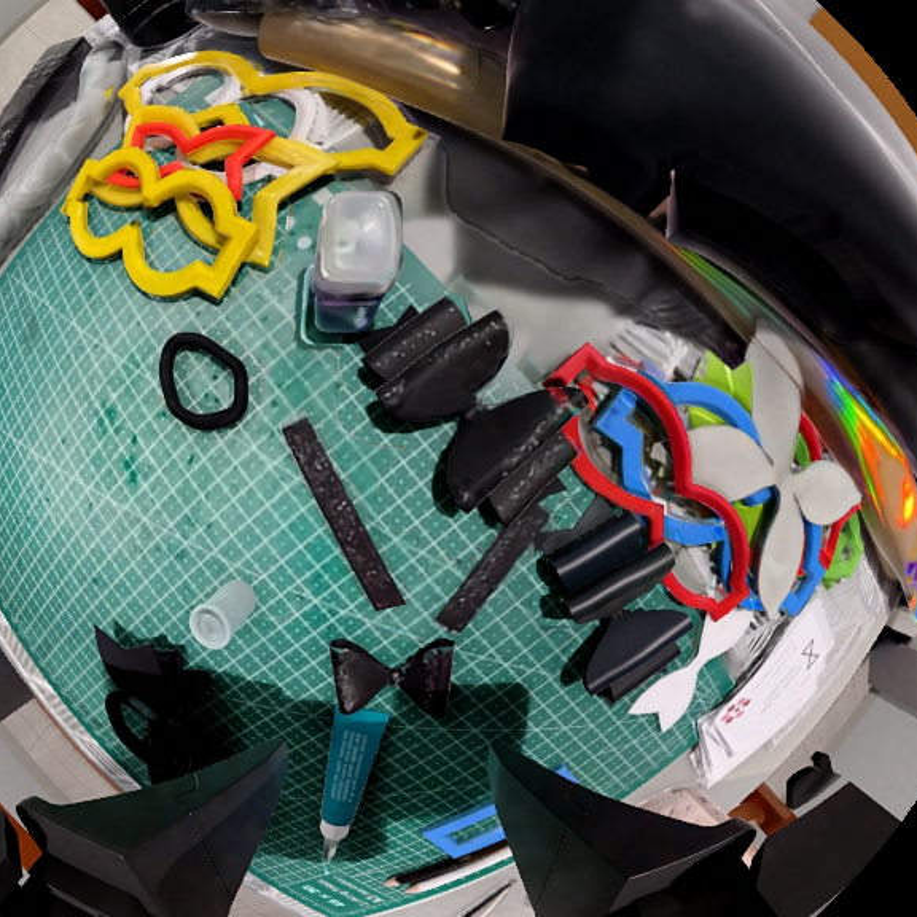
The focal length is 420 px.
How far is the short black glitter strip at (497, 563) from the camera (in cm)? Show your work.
Actual size ≈ 6.0 cm
Edges: (442, 626), (547, 507)
Apparent size = sqrt((547 - 442)^2 + (626 - 507)^2) = 159 px
Distance from the camera = focal length * actual size / apparent size = 420 * 6.0 / 159 = 15.8 cm
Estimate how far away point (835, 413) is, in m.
0.13
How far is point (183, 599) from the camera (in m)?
0.16
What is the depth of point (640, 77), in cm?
6.7
